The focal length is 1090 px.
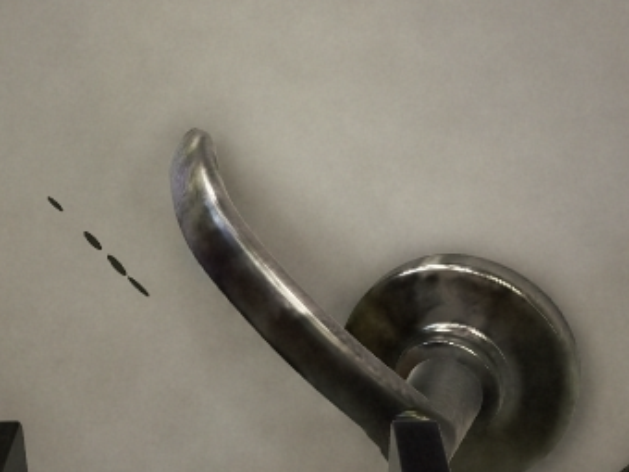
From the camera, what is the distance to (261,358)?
44.4cm

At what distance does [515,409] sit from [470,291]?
4.7 centimetres

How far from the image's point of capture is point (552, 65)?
0.372 metres

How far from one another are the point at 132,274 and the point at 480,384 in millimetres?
155

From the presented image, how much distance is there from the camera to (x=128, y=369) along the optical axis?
46.9cm

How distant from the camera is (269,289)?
357 millimetres

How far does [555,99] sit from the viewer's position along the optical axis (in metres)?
0.374

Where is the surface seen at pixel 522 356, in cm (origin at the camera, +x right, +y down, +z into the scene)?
(7.4, 4.3, 38.9)

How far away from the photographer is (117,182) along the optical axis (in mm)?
444

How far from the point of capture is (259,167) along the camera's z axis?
1.377 ft

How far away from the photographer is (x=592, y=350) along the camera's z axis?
0.396 m

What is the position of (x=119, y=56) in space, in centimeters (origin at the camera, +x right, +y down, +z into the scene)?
(-7.7, -7.0, 42.7)

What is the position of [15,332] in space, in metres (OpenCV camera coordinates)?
(-0.135, 0.043, 0.485)

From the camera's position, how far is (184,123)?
42.5 cm
